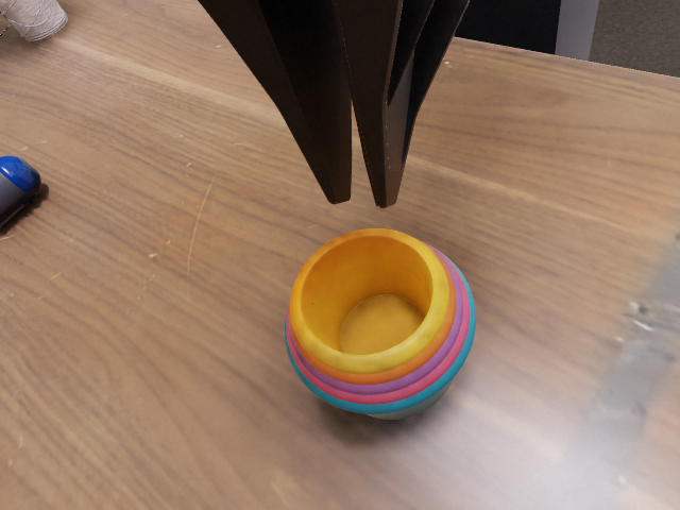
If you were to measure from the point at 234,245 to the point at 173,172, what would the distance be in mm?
89

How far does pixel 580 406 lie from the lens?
193mm

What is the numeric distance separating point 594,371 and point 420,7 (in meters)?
0.16

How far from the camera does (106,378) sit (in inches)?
10.08

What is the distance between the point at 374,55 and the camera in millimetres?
106

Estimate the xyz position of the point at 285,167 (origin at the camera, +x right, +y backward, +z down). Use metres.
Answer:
(-0.035, -0.311, -0.055)

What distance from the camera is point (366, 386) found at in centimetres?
16.3

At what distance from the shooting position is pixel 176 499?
0.697ft

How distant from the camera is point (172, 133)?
14.21 inches

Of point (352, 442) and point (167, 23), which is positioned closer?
point (352, 442)

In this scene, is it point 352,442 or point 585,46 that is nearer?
point 352,442

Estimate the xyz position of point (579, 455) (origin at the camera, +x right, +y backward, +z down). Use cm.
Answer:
(9.0, -18.4, 7.5)

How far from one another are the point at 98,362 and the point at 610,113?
0.31m

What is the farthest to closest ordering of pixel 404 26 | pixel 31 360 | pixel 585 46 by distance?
pixel 585 46
pixel 31 360
pixel 404 26

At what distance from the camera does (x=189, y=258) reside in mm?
288

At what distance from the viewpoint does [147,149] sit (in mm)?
358
